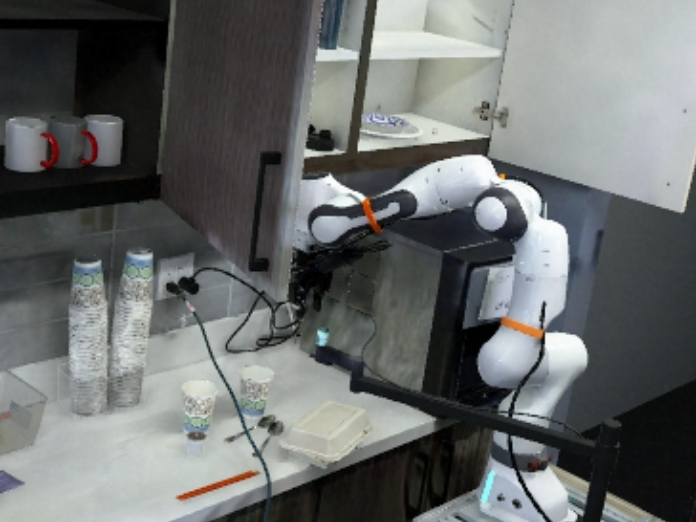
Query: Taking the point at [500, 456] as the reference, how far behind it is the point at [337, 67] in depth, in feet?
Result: By about 1.2 feet.
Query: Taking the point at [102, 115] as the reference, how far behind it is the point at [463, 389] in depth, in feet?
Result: By about 2.1 feet.
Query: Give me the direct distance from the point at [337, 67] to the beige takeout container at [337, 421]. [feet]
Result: My estimate is 2.9 feet.
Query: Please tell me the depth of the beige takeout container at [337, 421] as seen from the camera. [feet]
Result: I'd say 8.7 feet.
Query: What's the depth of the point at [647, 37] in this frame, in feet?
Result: That's 9.3 feet.
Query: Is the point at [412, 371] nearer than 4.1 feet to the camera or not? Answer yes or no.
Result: No
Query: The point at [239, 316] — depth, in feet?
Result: Close to 10.2 feet.
